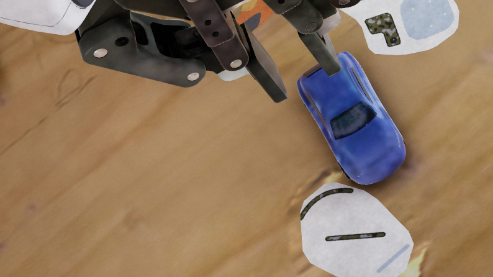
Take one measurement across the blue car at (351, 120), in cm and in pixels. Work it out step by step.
True size ~ 3.1 cm
Edges: (324, 137), (381, 103)
Apparent size = sqrt((381 - 324)**2 + (137 - 103)**2) = 66 px
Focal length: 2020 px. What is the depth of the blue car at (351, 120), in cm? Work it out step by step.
Depth = focal length * true size / apparent size = 2020 * 3.1 / 66 = 94.9 cm
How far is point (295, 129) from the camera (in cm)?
97.8
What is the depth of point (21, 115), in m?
1.043
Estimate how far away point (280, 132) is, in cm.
98.1
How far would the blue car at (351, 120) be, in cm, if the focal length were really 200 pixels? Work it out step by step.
Depth = focal length * true size / apparent size = 200 * 3.1 / 66 = 9.4 cm
